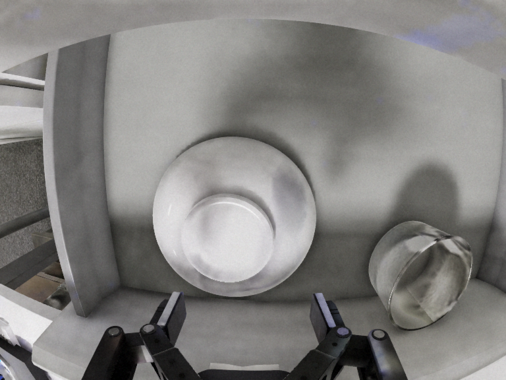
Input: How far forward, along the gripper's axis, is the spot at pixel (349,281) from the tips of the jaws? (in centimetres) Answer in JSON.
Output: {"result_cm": 7.5}
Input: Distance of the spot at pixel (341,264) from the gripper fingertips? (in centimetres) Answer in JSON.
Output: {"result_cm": 12.4}
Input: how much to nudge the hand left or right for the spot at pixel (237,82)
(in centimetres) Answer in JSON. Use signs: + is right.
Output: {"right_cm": -1.0}
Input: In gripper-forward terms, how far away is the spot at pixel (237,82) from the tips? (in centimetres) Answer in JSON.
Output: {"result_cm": 7.6}
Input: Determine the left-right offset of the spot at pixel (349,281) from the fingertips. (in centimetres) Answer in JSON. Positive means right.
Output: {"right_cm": 11.0}
